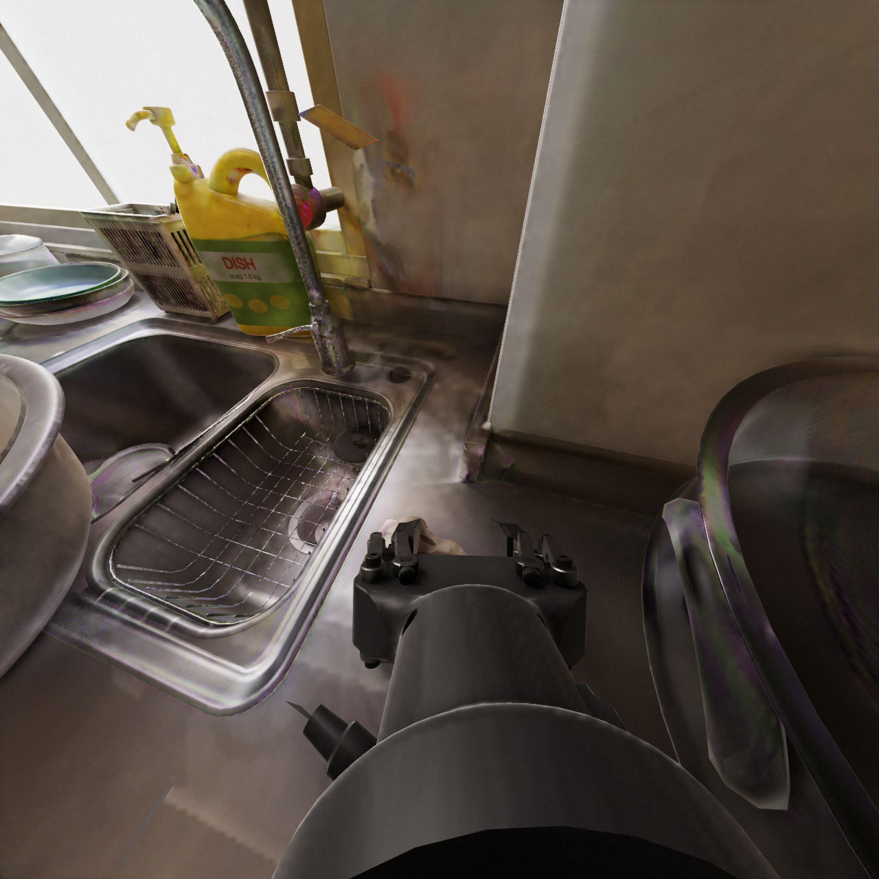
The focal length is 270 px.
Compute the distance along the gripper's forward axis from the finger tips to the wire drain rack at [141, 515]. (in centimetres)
Approx. 4.3 centimetres

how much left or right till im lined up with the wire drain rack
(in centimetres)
31.2 centimetres left

